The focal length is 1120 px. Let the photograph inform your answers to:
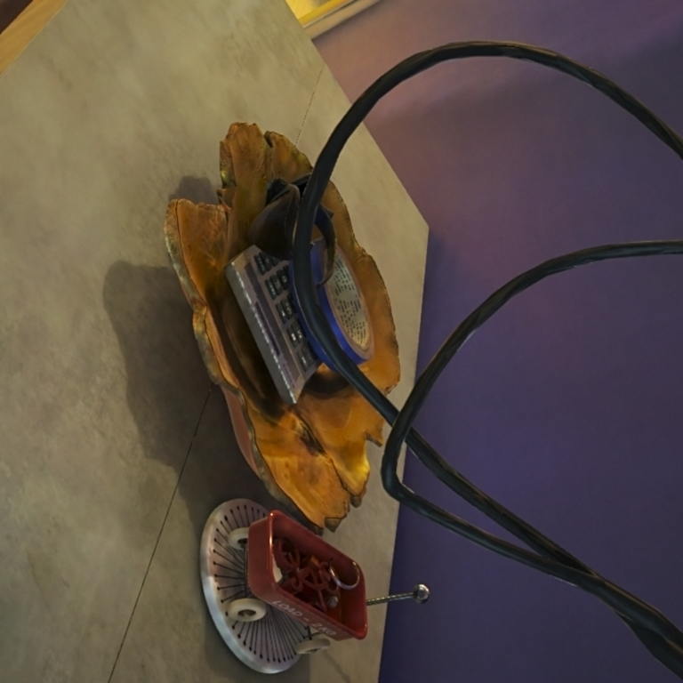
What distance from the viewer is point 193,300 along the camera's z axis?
0.629 m

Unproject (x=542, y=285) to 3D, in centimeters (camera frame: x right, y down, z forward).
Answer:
(18.3, -5.1, 101.9)

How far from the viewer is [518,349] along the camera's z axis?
96.8 centimetres

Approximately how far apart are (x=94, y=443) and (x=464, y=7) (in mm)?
1246

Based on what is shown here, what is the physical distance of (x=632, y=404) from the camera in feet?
2.748

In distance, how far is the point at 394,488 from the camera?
1.054ft

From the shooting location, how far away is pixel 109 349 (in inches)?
24.92

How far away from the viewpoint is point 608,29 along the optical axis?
133.3 cm

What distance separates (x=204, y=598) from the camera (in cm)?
62.5

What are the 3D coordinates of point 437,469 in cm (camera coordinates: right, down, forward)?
(3.0, 4.0, 35.3)

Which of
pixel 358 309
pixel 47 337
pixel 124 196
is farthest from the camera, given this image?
pixel 358 309

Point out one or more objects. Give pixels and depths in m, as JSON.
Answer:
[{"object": "red trolley", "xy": [261, 544], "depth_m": 0.614}, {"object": "small red trinket", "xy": [319, 580], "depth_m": 0.656}]

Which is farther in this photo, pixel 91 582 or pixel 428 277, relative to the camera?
pixel 428 277

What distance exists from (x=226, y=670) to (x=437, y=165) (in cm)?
82.4

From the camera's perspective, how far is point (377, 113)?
61.02 inches

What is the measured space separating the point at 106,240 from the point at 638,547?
0.393 meters

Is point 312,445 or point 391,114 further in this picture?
point 391,114

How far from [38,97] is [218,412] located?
0.219 m
